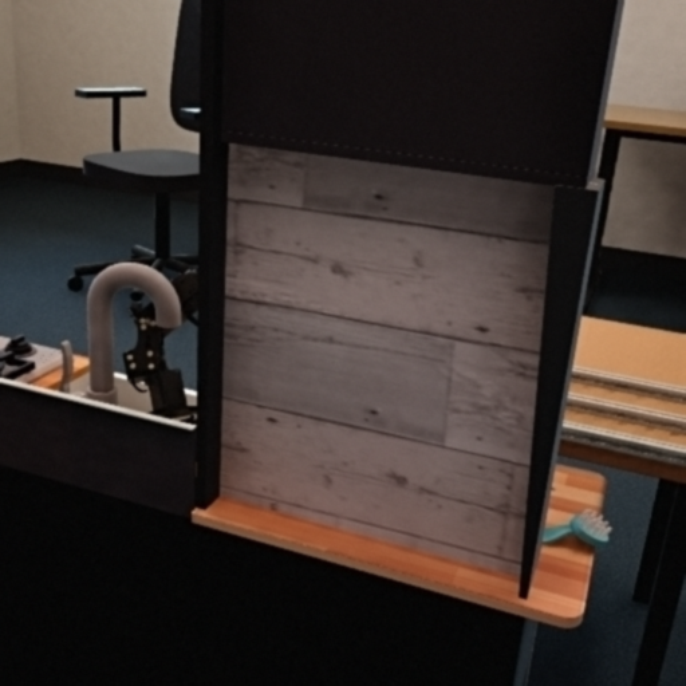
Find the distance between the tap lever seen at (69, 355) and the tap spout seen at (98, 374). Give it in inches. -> Roughly 2.0in.
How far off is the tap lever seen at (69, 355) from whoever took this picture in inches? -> Roughly 40.6in.
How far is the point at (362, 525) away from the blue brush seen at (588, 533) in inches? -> Roughly 9.4in.
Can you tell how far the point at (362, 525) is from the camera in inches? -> Roughly 36.0in.
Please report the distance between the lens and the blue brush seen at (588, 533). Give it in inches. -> Roughly 36.1in.
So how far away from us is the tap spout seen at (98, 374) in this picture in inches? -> Roughly 39.8in.
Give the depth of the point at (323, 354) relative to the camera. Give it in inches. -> Roughly 34.1in.
